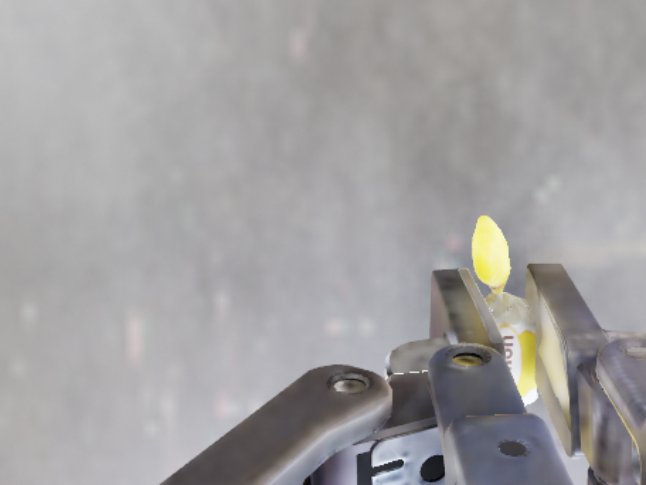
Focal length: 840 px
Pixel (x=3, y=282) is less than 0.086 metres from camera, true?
no
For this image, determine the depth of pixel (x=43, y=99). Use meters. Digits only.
0.182
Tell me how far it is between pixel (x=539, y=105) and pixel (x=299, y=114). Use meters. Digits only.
0.052
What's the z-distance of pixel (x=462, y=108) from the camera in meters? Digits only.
0.181
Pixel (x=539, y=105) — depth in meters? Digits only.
0.180
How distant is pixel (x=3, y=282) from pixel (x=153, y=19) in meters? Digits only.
0.070
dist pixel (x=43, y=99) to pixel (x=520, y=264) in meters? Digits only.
0.111
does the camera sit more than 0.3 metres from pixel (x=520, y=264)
no
